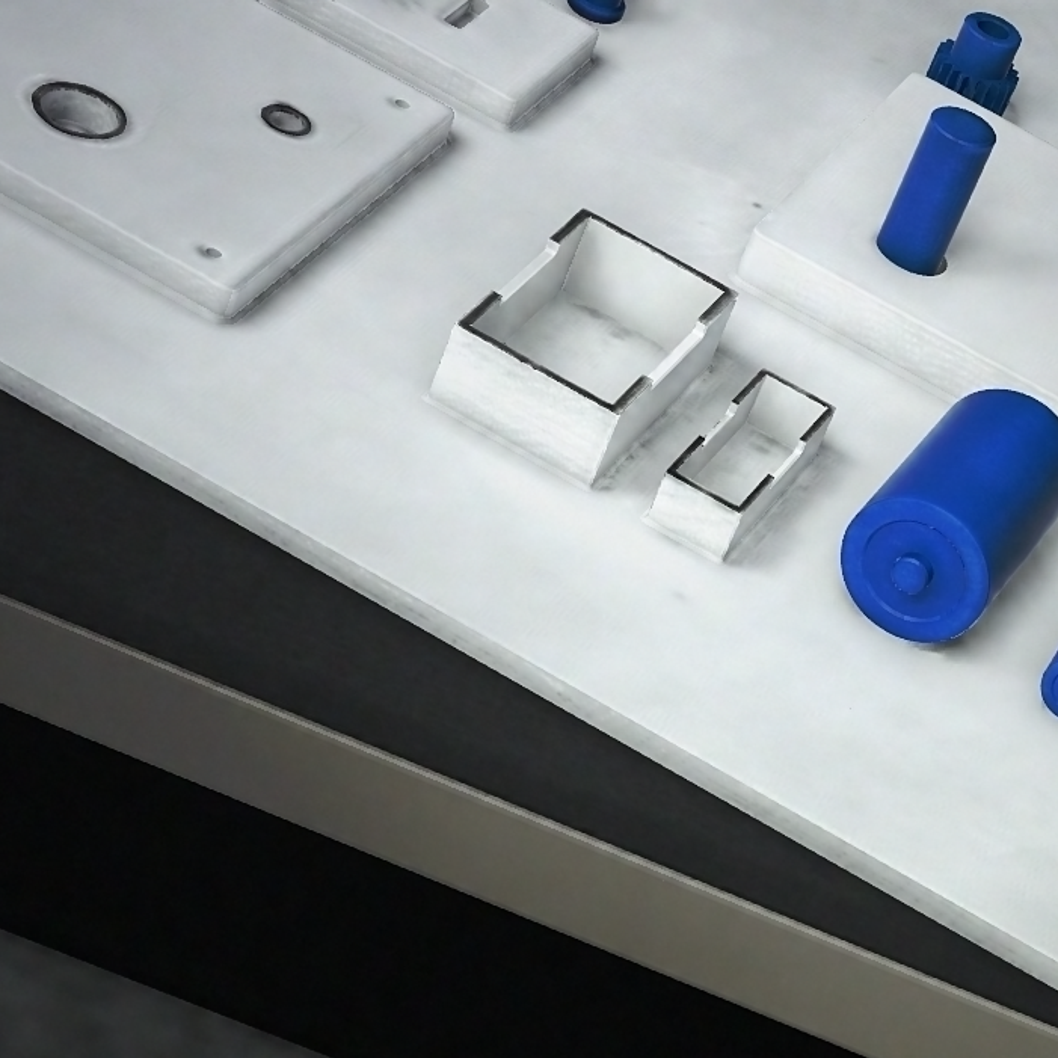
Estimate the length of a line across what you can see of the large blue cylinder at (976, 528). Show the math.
Physical span: about 3.3 cm
Endpoints: (902, 463), (1020, 567)
Apparent span = sqrt((1020 - 902)^2 + (567 - 463)^2) = 157 px
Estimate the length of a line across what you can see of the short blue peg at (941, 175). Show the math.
Physical span: about 3.9 cm
Endpoints: (901, 268), (970, 111)
Apparent span = sqrt((970 - 901)^2 + (268 - 111)^2) = 171 px
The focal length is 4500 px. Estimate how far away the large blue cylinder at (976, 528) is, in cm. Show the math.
Distance = focal length * physical span / apparent span = 4500 * 3.3 / 157 = 94.6 cm
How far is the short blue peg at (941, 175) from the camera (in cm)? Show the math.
Distance = focal length * physical span / apparent span = 4500 * 3.9 / 171 = 102.6 cm
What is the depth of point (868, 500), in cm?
97.1
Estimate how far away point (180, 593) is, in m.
0.870
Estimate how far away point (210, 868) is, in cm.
197.1
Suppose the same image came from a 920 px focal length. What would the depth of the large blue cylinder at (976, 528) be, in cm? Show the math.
Distance = focal length * physical span / apparent span = 920 * 3.3 / 157 = 19.3 cm
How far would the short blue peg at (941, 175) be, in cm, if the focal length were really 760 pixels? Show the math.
Distance = focal length * physical span / apparent span = 760 * 3.9 / 171 = 17.3 cm
